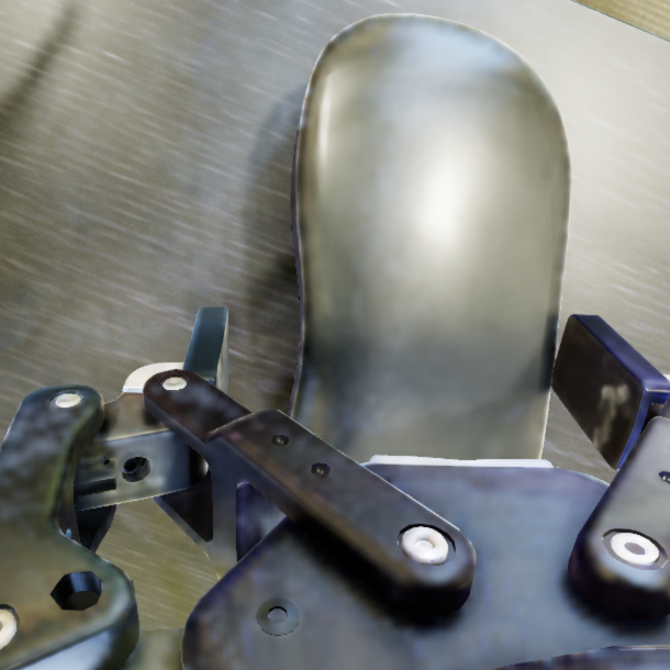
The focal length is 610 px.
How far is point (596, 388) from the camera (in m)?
0.139
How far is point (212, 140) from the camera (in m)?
0.192
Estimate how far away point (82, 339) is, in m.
0.201
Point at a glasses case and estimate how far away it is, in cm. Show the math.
Location: (437, 101)
Edges: (292, 236), (567, 241)
Size in pixels = sqrt((567 - 292)**2 + (241 - 236)**2) = 275 px
True size ~ 7.0 cm
Distance = focal length * true size / size in pixels = 610 * 7.0 / 275 = 15.5 cm
